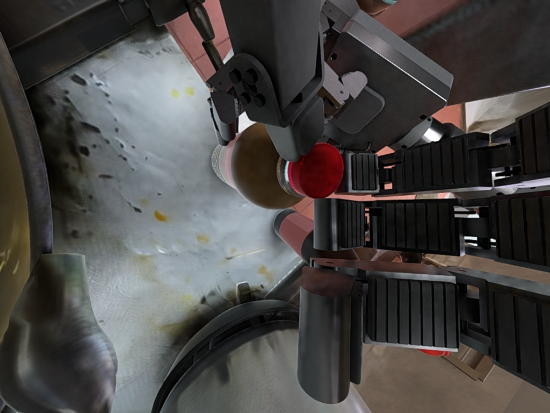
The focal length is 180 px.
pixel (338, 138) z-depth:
21.9 centimeters
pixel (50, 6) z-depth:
17.1 centimeters
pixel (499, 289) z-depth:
5.4 centimeters
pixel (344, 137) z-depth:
21.4 centimeters
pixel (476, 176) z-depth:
7.7 centimeters
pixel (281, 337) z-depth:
28.4 centimeters
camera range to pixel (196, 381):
24.5 centimeters
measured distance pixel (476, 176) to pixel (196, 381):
36.4 centimeters
